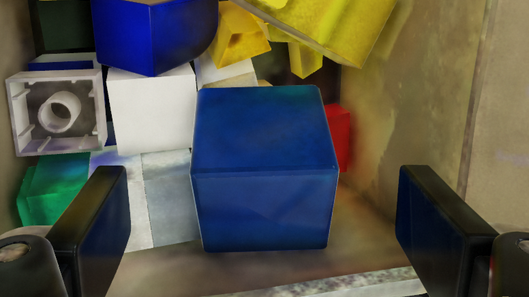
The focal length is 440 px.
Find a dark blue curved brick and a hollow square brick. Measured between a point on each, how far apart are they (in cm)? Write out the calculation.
Dark blue curved brick: pixel (131, 16), depth ≈ 16.2 cm
Hollow square brick: pixel (67, 125), depth ≈ 17.0 cm
Difference across the image ≈ 4.8 cm
Depth difference = 17.0 - 16.2 = 0.8 cm
Straight-line distance = √(difference across the image² + depth difference²) = √(4.8² + 0.8²) = 4.9 cm
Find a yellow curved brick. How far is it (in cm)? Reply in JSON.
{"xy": [341, 5], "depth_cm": 16.6}
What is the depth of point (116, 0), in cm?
16.3
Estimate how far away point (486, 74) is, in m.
0.13
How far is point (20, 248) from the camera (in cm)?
6.9
